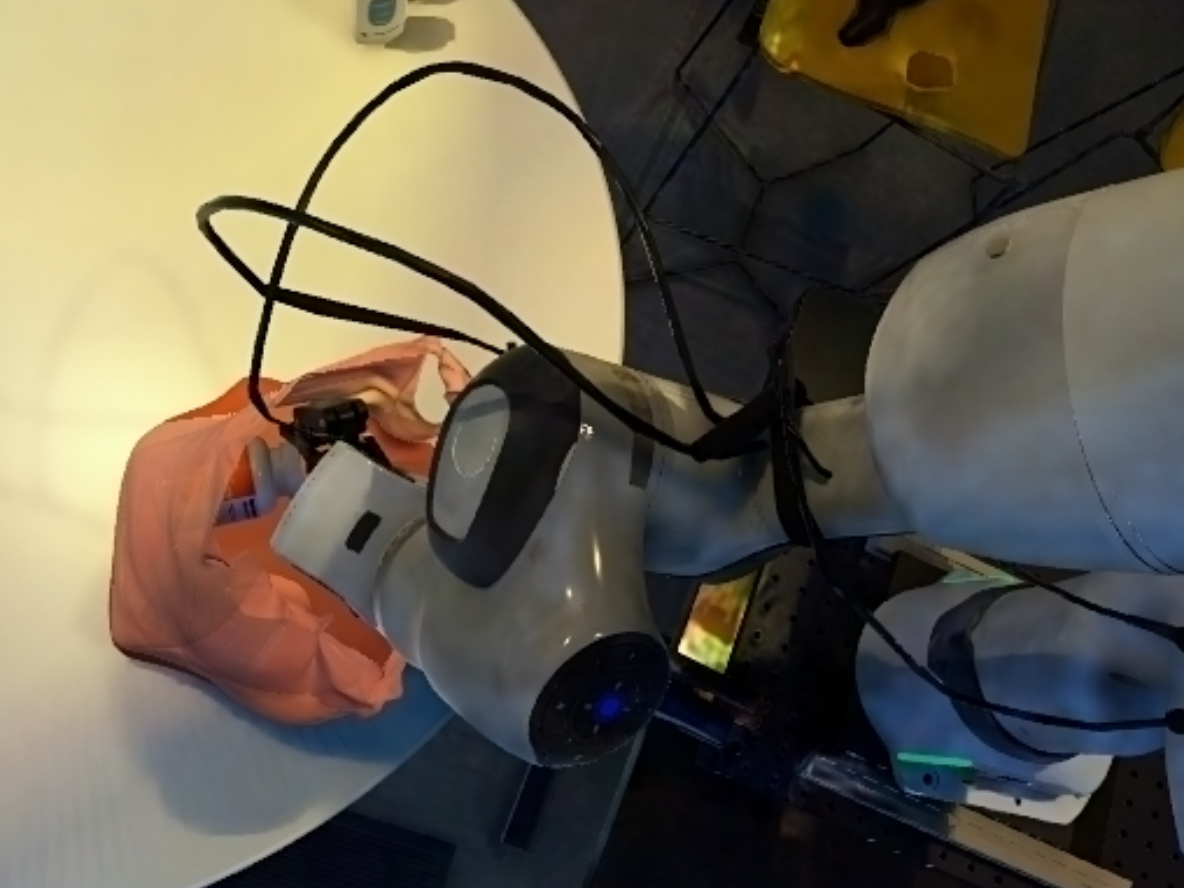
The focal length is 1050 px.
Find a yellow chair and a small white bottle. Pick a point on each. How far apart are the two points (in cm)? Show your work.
Yellow chair: pixel (996, 68), depth ≈ 148.7 cm
Small white bottle: pixel (381, 12), depth ≈ 82.7 cm
Difference across the image ≈ 76.7 cm
Depth difference = 148.7 - 82.7 = 66.0 cm
Straight-line distance = √(difference across the image² + depth difference²) = √(76.7² + 66.0²) = 101.2 cm
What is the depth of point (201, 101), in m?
0.82
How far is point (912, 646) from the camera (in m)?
0.79
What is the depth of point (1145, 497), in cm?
25.7
